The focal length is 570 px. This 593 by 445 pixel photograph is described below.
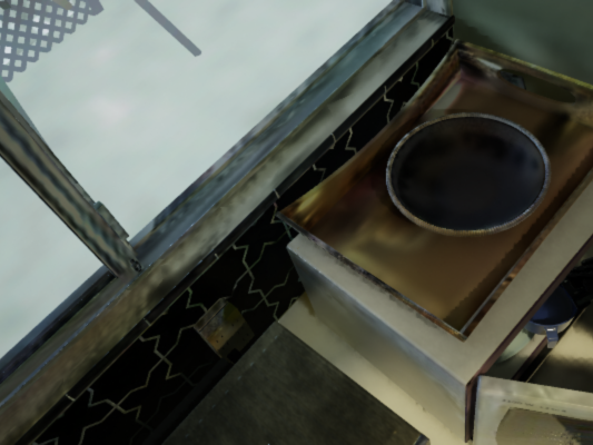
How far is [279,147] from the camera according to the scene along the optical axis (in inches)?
42.14

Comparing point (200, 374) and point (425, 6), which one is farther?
point (425, 6)

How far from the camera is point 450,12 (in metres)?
1.178

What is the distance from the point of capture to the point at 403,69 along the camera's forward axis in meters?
1.134

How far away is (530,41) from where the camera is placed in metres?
1.096

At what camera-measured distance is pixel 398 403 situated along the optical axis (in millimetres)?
1077

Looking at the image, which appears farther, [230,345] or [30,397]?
[230,345]

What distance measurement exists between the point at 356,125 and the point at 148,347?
561 millimetres

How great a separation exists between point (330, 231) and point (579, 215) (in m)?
0.391

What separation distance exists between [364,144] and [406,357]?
1.520 feet

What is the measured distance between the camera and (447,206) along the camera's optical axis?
3.022 ft

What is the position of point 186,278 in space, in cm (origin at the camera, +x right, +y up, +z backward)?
(-18.2, -9.3, -94.9)

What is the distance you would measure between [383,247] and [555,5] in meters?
0.539

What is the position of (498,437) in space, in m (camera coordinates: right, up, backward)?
(0.315, -0.335, -0.879)

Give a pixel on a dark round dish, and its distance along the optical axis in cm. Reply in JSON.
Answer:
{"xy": [452, 154], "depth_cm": 97.1}

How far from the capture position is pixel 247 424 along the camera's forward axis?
86.1 centimetres

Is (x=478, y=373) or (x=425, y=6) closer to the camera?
(x=478, y=373)

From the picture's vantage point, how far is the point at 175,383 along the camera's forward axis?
3.501ft
